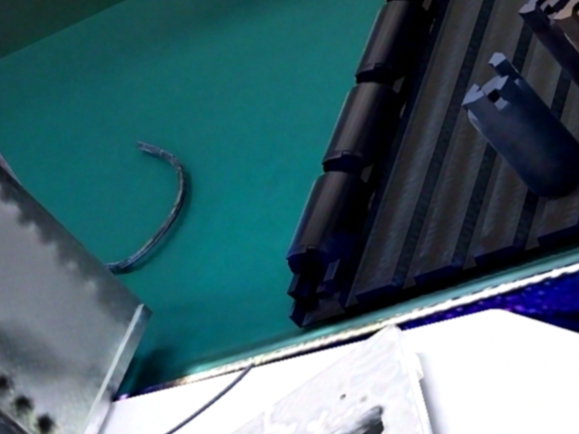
Input: how far past the spot at pixel x=499, y=233 is the black cord located at x=165, y=229, depth-wise
Answer in cm.
Output: 23.1 cm
Input: Judging from the image, how far is the black cord located at x=165, y=229 from the spot at pixel x=108, y=367 in cm?
Output: 14.1 cm
Input: Compute the norm of the vector from the spot at pixel x=431, y=259 to the spot at pixel x=473, y=227. Answer in cm.
Output: 2.4 cm
Input: The spot at pixel x=499, y=233 from the spot at pixel x=326, y=196, distance in cm?
Output: 11.2 cm
Input: Does the gap between the lens and the spot at pixel x=473, y=227 exceed 40 cm? Yes or no?
Output: yes
Input: From the viewpoint of this shot, is the spot at pixel x=326, y=196 under 50 cm away? Yes or no?
Output: no
Input: i need the depth for the spot at pixel x=431, y=259
Answer in cm.
Output: 92.8 cm
